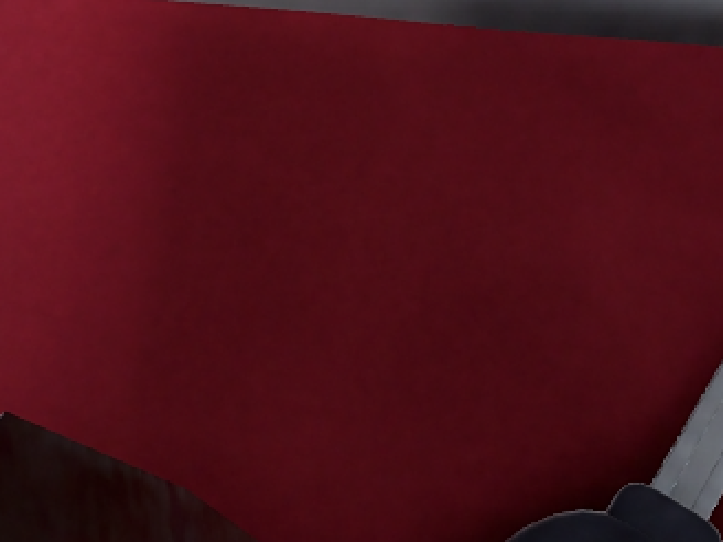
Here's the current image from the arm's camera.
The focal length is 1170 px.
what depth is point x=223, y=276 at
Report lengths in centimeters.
Measured from the camera, point x=223, y=276 is 13.5 centimeters away.
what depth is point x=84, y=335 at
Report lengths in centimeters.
Measured from the camera, point x=84, y=335 is 13.3 centimeters away.
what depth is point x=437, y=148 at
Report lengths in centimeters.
Measured from the camera, point x=437, y=148 is 13.8 centimeters away.
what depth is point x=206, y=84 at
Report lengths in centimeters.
Measured from the camera, point x=206, y=84 is 14.3 centimeters away.
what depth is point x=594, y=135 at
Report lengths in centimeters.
Measured from the camera, point x=594, y=135 is 13.6 centimeters away.
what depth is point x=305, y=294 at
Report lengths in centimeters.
Measured from the camera, point x=305, y=294 is 13.3 centimeters away.
